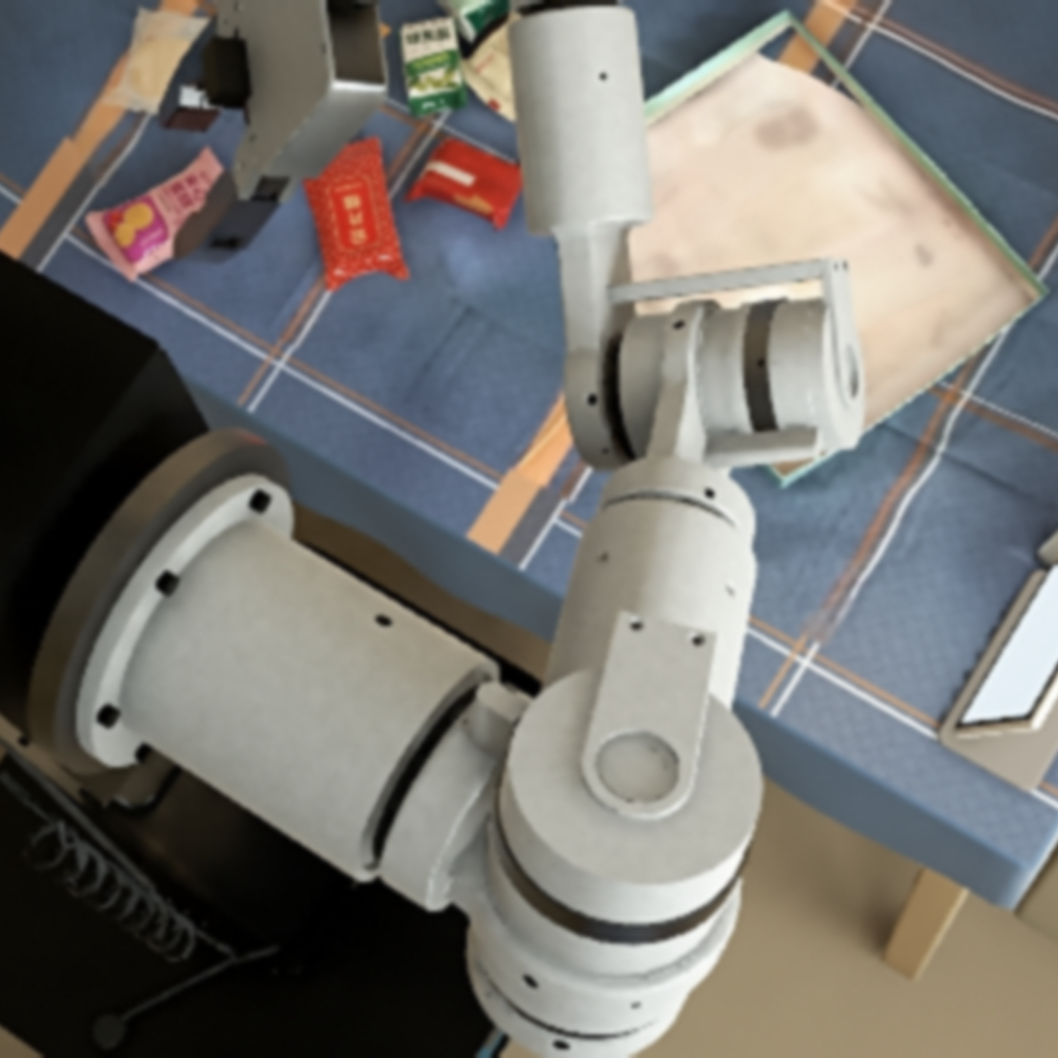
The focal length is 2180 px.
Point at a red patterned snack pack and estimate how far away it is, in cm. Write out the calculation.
Location: (354, 207)
Endpoints: (315, 224), (390, 207)
Size in pixels = sqrt((390 - 315)^2 + (224 - 207)^2) = 77 px
Real size ≈ 5.7 cm
Distance from the camera = focal length * real size / size in pixels = 2180 * 5.7 / 77 = 161.4 cm
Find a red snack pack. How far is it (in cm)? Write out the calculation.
Location: (451, 166)
Endpoints: (423, 168), (513, 201)
Size in pixels = sqrt((513 - 423)^2 + (201 - 168)^2) = 96 px
Real size ≈ 7.3 cm
Distance from the camera = focal length * real size / size in pixels = 2180 * 7.3 / 96 = 165.8 cm
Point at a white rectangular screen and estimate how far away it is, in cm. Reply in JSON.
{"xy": [1033, 650], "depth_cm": 139.5}
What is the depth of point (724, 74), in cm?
163.0
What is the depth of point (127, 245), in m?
1.608
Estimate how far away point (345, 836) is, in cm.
93.3
